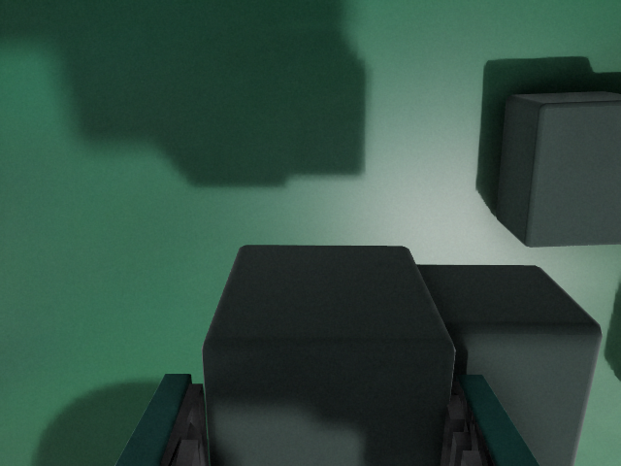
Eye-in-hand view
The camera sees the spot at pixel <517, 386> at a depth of 0.086 m.
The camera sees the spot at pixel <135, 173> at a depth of 0.191 m.
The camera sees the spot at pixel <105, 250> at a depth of 0.201 m.
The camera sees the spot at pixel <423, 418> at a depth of 0.074 m.
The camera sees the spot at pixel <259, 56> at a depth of 0.177 m.
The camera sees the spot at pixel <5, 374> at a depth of 0.220 m.
